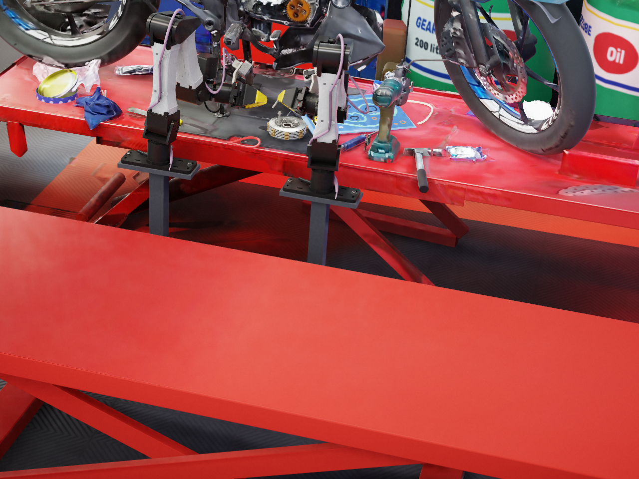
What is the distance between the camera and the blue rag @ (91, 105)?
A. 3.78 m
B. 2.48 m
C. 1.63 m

A.

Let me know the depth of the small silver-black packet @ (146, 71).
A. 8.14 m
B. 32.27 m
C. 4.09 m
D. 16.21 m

C.

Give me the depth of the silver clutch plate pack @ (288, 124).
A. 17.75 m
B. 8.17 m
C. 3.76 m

C.

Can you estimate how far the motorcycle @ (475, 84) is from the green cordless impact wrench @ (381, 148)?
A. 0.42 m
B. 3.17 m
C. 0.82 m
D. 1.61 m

A.

